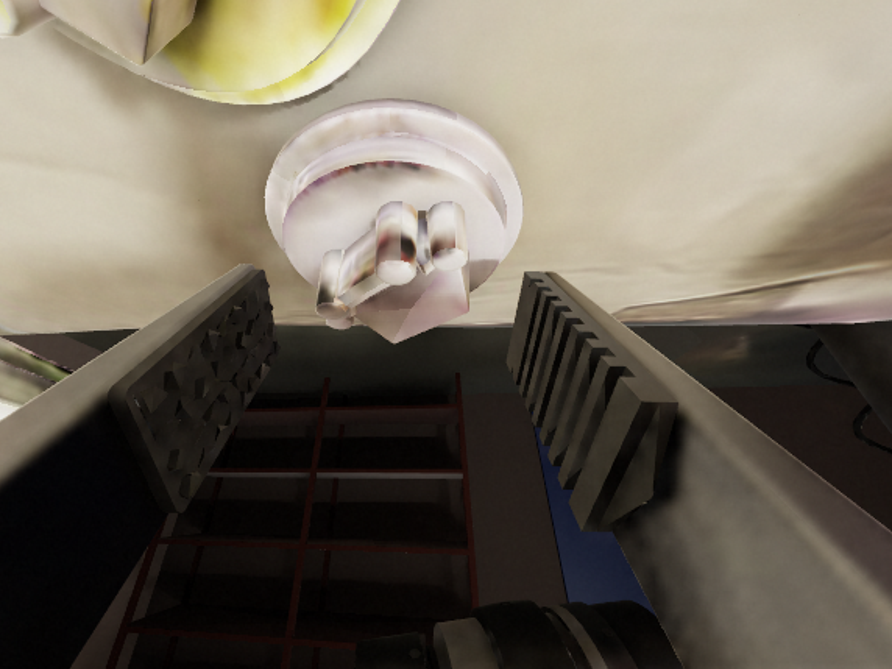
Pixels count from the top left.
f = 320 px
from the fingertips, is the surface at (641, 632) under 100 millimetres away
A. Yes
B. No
B
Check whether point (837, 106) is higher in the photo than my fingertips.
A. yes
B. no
A
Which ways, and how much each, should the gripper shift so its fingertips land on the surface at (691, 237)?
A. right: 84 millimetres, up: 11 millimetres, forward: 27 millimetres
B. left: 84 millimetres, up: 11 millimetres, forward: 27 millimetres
A
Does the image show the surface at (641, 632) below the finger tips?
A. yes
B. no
A
